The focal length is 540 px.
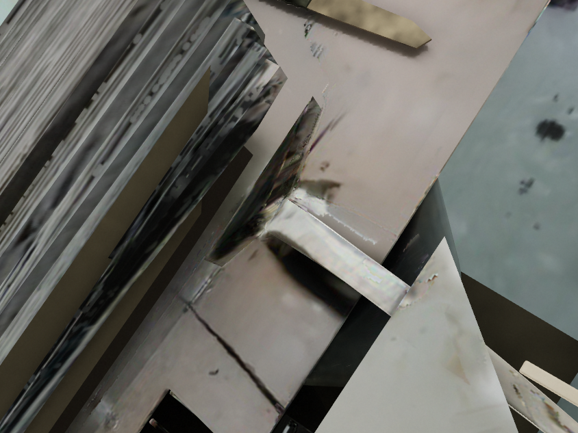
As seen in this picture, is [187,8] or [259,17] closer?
[187,8]

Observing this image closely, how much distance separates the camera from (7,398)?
0.207 meters

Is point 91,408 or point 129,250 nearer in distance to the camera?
point 129,250

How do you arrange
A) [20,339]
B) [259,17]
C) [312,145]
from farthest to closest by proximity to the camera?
[259,17] → [312,145] → [20,339]

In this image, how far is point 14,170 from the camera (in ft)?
0.634

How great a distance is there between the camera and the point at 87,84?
0.650 ft

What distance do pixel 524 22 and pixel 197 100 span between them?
0.157 metres

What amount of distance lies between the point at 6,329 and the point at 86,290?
35 millimetres

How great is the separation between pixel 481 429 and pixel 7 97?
0.710ft

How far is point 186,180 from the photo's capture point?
21.4cm

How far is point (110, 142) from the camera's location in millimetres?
207

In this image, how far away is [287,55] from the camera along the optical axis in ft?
0.981

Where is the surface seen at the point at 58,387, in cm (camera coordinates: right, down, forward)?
(-10.1, 7.5, 22.9)

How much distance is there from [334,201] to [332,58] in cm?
7.9

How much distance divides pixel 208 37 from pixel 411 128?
108 millimetres

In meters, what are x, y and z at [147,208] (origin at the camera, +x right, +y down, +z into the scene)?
(-0.057, -0.003, 0.213)

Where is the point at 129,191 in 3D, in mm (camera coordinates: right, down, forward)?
(-61, -9, 203)

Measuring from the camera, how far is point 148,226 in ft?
0.702

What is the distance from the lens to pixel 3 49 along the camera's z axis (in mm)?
215

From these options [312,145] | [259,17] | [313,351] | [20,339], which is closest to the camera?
[20,339]

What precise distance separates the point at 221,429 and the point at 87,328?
3.39 inches

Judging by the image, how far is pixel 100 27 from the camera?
198 mm

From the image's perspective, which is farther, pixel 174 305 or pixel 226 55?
pixel 174 305
